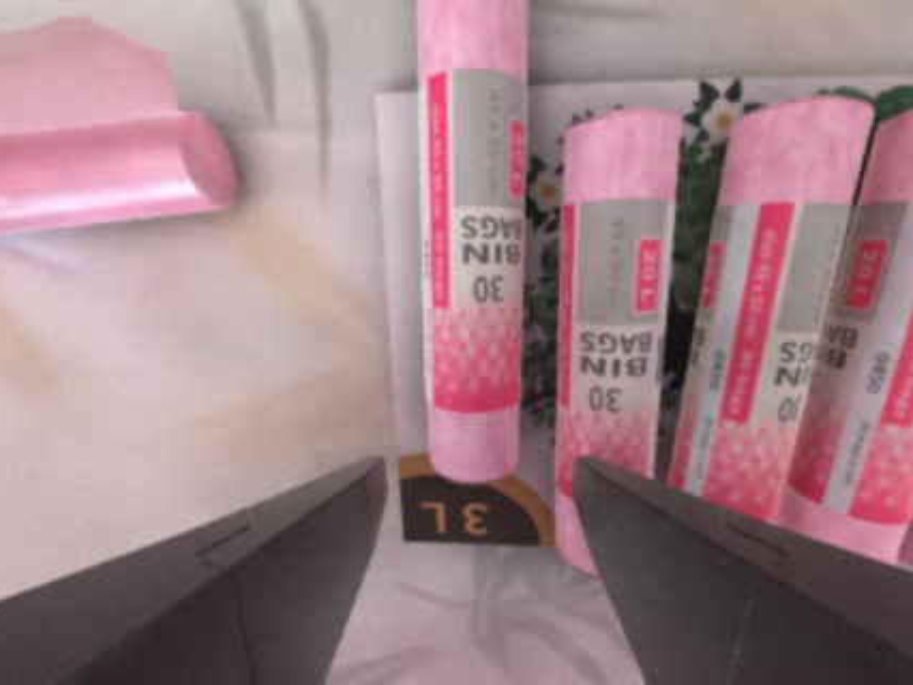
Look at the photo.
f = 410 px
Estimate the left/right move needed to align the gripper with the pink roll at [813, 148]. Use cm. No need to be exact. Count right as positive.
7
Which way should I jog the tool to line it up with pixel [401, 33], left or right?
left
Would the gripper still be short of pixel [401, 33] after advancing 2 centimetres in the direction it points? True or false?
True
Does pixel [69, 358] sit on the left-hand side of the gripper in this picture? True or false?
True
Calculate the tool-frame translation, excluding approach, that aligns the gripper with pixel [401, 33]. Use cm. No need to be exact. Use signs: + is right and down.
[-2, -11]
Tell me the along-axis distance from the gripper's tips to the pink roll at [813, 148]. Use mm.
13
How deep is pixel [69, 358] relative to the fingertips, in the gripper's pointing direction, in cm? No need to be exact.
4
